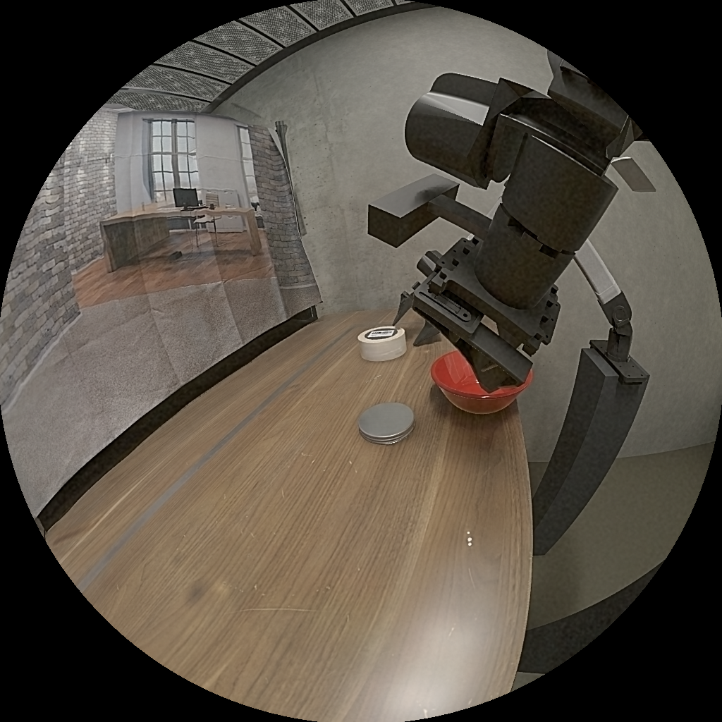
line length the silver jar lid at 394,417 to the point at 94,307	617 millimeters
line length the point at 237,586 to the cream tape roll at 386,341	517 millimeters
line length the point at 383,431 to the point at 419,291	220 millimeters
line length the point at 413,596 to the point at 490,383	203 millimeters
